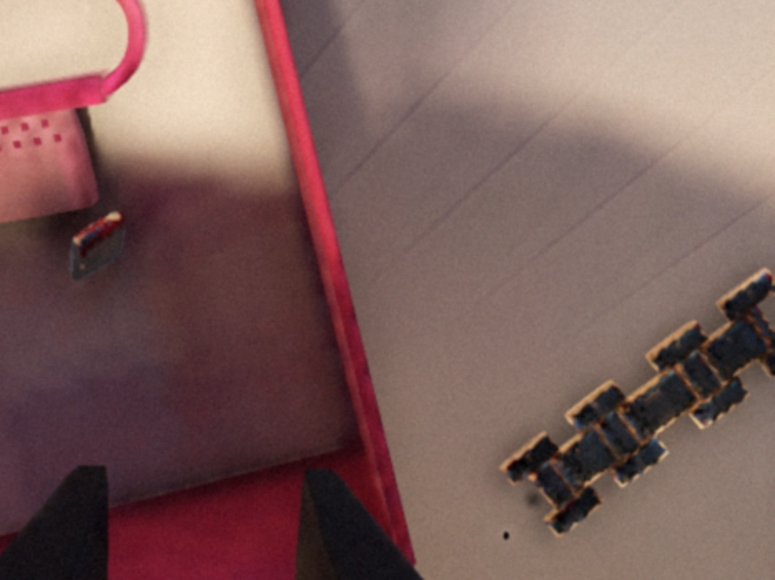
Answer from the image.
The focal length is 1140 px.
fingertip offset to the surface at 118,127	Left 1.2 cm, then up 1.5 cm, then forward 6.3 cm
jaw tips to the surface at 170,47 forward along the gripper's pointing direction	6.7 cm
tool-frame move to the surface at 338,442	Right 1.9 cm, then down 2.8 cm, then forward 4.5 cm
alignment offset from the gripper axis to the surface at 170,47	Left 0.5 cm, then up 2.5 cm
